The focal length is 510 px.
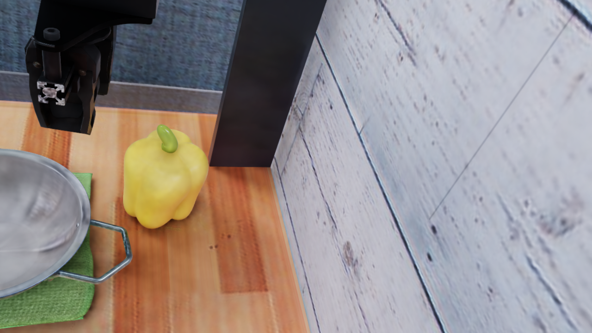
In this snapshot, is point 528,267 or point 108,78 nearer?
point 528,267

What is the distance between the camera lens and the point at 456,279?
173 mm

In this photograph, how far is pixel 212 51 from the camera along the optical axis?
0.40 m

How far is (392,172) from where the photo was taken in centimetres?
21.5

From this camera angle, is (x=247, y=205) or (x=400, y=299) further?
(x=247, y=205)

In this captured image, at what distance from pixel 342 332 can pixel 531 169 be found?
0.483 ft

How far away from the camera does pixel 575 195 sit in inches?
5.09

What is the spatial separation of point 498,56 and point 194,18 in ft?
0.89

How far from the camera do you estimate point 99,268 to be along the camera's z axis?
0.957 ft

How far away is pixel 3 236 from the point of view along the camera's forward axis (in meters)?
0.28

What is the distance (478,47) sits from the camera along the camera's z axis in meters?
0.17

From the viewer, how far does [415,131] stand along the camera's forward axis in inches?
7.87

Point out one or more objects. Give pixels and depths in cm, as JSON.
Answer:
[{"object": "yellow bell pepper", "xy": [168, 173], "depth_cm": 28.6}, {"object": "silver metal wok", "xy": [35, 223], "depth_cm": 29.3}]

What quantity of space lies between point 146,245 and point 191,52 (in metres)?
0.17

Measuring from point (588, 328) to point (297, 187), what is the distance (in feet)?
0.71

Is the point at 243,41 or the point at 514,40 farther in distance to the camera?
the point at 243,41

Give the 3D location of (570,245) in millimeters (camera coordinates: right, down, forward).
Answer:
(70, 20, 130)

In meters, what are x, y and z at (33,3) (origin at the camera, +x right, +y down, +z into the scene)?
(-0.178, -0.111, 0.346)
